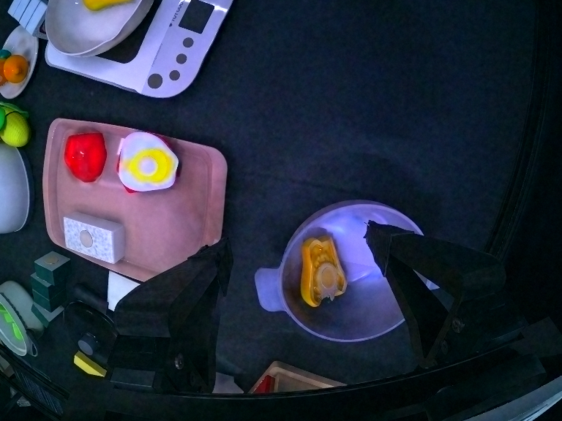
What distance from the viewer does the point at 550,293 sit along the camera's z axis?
158mm

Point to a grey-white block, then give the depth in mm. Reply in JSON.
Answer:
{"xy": [88, 229], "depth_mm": 242}

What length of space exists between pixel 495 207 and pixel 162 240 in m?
0.338

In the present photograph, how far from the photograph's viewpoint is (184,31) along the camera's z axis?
0.187 metres

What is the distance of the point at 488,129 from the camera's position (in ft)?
0.710

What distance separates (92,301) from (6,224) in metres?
0.148

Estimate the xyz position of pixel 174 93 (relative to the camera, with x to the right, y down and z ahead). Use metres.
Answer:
(-0.085, -0.093, 0.205)

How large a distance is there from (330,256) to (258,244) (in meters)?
0.066

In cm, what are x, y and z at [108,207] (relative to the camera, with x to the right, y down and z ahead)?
(-17.8, -0.3, 25.8)

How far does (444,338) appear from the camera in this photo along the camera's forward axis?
0.081m

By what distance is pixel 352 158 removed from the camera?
9.24 inches

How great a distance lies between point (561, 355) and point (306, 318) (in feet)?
0.646

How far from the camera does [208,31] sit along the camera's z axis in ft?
0.627

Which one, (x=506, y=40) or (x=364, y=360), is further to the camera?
(x=364, y=360)

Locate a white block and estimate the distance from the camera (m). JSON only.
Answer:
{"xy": [31, 8], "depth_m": 0.170}

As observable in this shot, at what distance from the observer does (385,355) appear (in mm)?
287

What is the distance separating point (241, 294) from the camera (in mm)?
275

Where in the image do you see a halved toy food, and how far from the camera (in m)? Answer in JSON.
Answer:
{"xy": [135, 172], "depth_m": 0.217}

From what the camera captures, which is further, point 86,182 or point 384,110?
point 86,182

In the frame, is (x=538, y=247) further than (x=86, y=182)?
No

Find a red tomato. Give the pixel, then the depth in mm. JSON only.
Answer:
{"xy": [81, 151], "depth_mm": 221}
